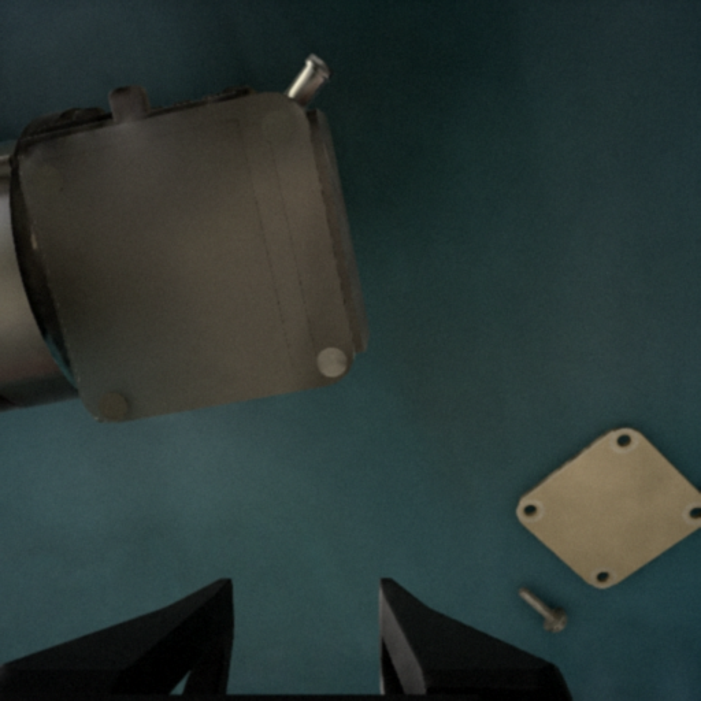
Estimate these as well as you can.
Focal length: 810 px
Q1. Verify: TCP axis passes within 4.1cm of the point at (251, 186).
A1. no

Q2. Relative move from jaws to the point at (548, 234)?
A2. right by 9.1cm, then up by 6.4cm, then forward by 16.7cm

Q3. Relative to the TCP, is the tan metal cover plate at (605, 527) off to the right?
A3. yes

Q4. how far should the hand go to the side and up or down to be in front of the point at (553, 344)
A4. right by 9.8cm, then up by 1.6cm

Q5. Along the direction of approach, how far does the tan metal cover plate lie ahead of the tips?
A5. 18.5cm

